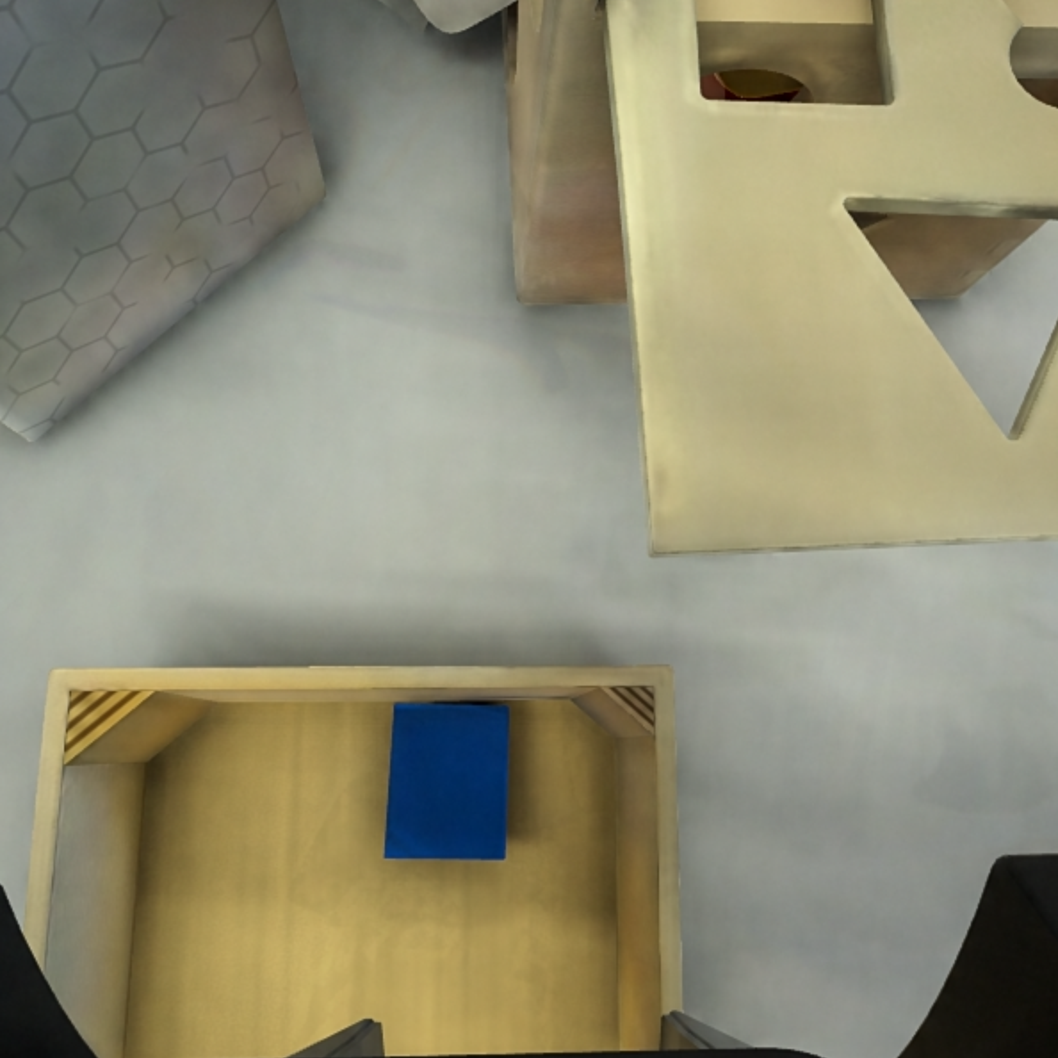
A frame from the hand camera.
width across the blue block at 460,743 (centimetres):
2.9
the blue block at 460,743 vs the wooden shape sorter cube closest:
wooden shape sorter cube
